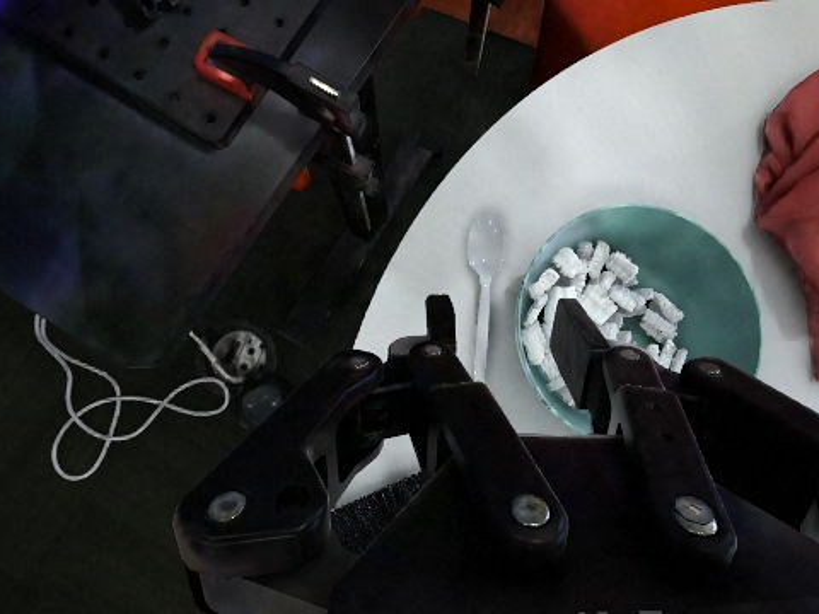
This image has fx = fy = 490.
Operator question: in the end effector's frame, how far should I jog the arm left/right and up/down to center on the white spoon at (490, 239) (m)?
It's 0.030 m right and 0.042 m down in the gripper's frame.

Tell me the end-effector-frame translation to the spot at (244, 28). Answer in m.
Measured from the fingertips in the gripper frame, the spot at (244, 28) lies 0.136 m left, 0.105 m up and 0.204 m forward.

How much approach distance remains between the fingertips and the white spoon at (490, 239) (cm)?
22.5 cm along the approach axis.

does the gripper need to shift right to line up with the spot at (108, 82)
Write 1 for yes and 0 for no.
0

